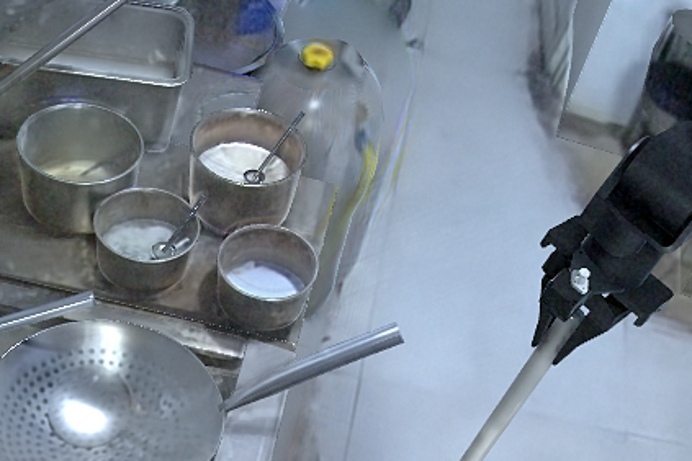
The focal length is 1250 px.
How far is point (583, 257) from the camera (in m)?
0.957
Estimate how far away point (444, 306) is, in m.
2.868
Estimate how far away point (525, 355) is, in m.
2.836
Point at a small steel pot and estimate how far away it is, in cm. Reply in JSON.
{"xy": [128, 226], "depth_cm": 171.7}
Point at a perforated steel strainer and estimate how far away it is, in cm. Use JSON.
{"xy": [105, 407], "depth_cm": 156.7}
